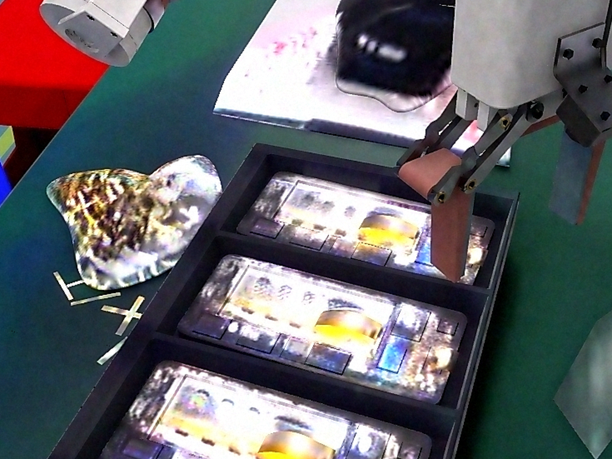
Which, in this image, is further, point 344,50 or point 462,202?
point 344,50

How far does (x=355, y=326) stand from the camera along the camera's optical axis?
53.0 centimetres

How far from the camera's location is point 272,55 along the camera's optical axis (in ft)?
2.830

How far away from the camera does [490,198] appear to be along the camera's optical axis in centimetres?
61.4

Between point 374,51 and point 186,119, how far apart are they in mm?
180

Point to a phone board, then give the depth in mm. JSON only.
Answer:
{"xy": [246, 451], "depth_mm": 471}

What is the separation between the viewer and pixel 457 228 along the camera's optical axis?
465mm

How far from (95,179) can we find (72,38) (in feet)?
0.471

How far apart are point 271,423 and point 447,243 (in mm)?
132

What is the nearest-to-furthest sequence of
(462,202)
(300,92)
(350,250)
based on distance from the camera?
(462,202), (350,250), (300,92)

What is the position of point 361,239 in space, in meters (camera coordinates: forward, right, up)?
(0.599, 0.036, -0.006)

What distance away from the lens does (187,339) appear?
533 mm

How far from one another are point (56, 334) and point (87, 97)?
11.55 inches

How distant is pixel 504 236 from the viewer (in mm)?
580

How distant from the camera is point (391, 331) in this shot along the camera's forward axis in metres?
0.532

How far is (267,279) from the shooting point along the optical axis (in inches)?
22.43

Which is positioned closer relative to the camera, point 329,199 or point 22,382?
point 22,382

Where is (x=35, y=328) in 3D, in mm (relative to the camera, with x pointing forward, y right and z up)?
(593, -177, -65)
